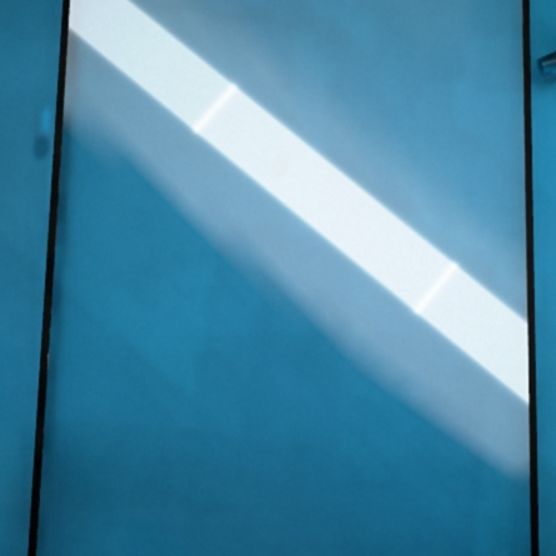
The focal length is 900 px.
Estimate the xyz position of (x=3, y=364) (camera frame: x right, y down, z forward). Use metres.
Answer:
(-0.040, 0.013, 0.133)

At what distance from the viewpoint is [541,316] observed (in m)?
0.132

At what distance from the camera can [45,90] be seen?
0.458ft

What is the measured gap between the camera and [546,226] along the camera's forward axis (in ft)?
0.440

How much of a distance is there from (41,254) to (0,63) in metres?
0.031

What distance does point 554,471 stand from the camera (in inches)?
5.03

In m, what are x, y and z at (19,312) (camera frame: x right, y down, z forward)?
(-0.038, 0.005, 0.134)

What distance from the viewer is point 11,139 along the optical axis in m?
0.138

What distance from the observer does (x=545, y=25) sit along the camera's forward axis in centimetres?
14.0

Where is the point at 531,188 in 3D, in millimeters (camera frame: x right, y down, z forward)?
(38, -13, 133)

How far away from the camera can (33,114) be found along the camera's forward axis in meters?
0.139

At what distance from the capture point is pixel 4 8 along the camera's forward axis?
14.2cm

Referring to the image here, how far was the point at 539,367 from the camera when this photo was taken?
0.130 meters
